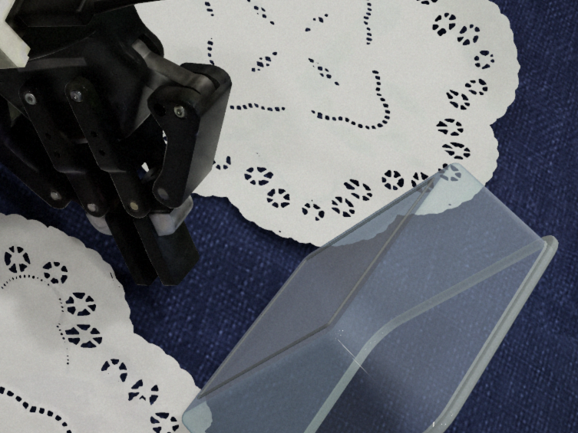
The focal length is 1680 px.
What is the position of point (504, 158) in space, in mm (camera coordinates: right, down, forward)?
(116, -31, 899)

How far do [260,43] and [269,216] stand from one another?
0.110 metres

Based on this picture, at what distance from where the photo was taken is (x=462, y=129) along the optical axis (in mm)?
895

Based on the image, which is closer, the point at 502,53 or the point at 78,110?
the point at 78,110

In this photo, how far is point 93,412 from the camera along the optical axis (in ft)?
2.324

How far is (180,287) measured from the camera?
766mm

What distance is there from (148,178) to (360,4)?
252 mm

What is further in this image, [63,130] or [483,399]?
[483,399]

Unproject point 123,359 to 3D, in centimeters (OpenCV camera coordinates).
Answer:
(-7.2, 6.2, 72.8)

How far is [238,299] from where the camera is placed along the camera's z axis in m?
0.776

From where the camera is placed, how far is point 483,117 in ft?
2.895

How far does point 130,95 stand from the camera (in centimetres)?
66.5

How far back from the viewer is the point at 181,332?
0.754 meters

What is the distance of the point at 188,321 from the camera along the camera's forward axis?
2.489ft

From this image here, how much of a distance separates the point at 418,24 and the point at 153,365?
282 mm

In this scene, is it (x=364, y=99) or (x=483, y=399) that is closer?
(x=483, y=399)

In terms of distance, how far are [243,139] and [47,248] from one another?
130mm
